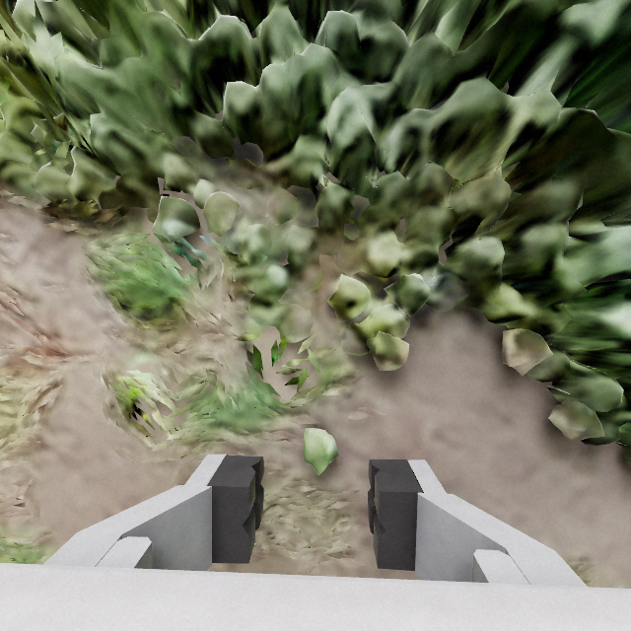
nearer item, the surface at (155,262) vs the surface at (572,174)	surface at (572,174)
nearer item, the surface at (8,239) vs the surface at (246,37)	surface at (246,37)
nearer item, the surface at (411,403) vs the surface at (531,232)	surface at (531,232)
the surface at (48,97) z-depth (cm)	10
